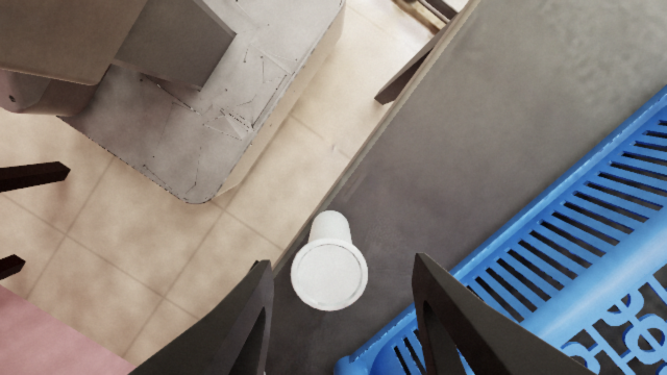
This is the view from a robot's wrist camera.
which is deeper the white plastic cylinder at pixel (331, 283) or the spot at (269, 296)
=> The white plastic cylinder at pixel (331, 283), it's more distant.
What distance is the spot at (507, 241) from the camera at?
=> 199 millimeters from the camera.
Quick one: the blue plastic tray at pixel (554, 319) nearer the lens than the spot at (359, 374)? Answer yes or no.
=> yes
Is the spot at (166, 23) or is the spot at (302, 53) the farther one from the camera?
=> My answer is the spot at (302, 53).
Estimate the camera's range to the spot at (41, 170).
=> Close to 796 millimeters.
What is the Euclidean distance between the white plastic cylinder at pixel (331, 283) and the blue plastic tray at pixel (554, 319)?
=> ~100 millimeters
